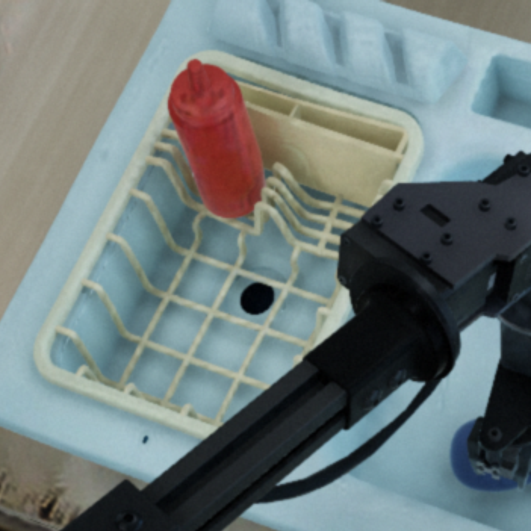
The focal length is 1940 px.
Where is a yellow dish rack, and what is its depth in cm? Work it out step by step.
Pixel: (351, 168)
Edge pixels: (144, 417), (319, 86)
Span in the image = sqrt((319 - 144)**2 + (417 - 86)**2) = 374 px
Real span ~ 18.3 cm
Distance = focal length * real span / span in the image = 1940 * 18.3 / 374 = 94.9 cm
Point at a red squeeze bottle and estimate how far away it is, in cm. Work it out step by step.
Pixel: (200, 100)
Edge pixels: (183, 149), (252, 126)
Span in the image = sqrt((252 - 183)**2 + (149 - 126)**2) = 73 px
Real span ~ 3.3 cm
Distance = focal length * real span / span in the image = 1940 * 3.3 / 73 = 87.7 cm
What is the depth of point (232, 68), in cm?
93.8
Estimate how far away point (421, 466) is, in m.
0.909
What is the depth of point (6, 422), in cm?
87.6
